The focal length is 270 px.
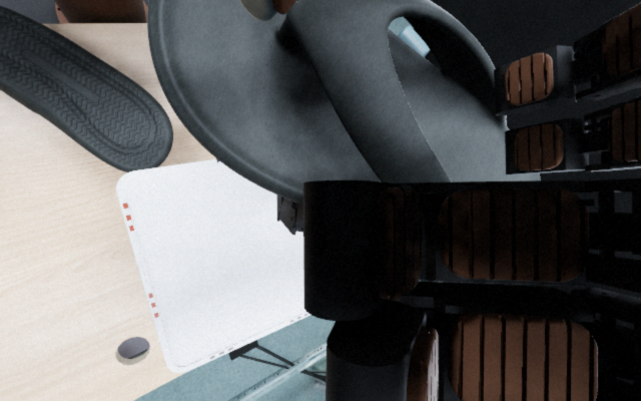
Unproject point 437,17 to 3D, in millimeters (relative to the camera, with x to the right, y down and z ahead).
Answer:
(50, -78, 116)

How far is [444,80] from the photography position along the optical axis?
0.555ft

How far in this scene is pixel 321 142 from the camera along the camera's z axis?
0.500 feet

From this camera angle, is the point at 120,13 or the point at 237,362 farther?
the point at 237,362

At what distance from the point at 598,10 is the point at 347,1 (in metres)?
1.34

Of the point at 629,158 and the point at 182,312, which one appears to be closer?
the point at 629,158

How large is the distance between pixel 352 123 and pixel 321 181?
3.44 inches

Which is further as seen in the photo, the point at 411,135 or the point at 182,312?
the point at 182,312

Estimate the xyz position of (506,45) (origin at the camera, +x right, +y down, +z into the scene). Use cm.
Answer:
(78.8, -65.7, 115.9)

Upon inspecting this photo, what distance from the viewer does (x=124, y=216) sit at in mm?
303

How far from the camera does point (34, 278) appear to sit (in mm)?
401

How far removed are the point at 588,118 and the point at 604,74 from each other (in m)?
0.02

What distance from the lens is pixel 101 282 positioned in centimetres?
44.0

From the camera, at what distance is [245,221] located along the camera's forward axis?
37.0cm

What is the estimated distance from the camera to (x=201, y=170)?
338 millimetres

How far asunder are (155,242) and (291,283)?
0.19 m

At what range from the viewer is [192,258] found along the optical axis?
0.34 metres
